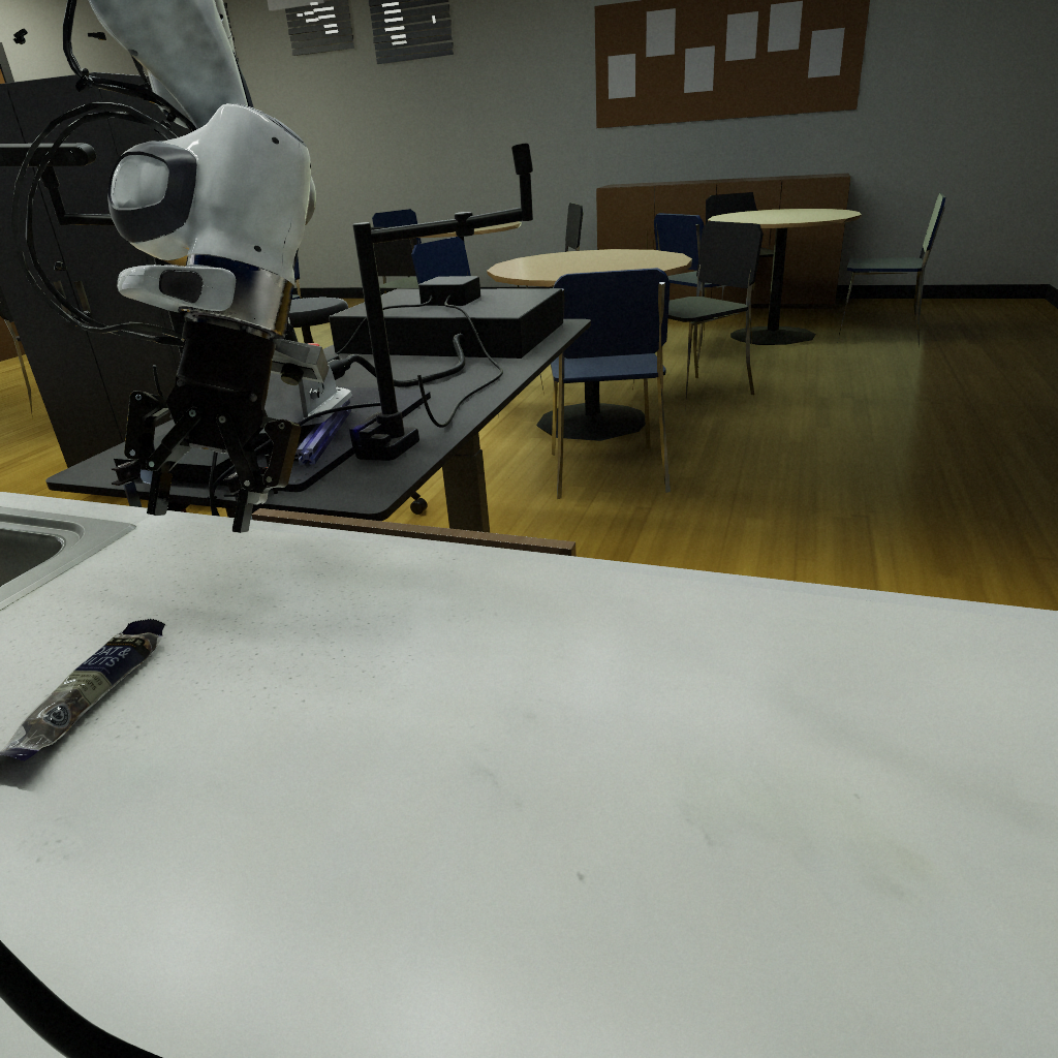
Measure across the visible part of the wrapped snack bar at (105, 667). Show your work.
Real size ≈ 15.7 cm
Endpoints: (10, 756), (158, 619)
Size in pixels = √((158 − 10)² + (756 − 619)²) = 202 px
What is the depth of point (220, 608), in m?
0.686
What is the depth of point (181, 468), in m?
1.110
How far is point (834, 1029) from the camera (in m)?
0.335
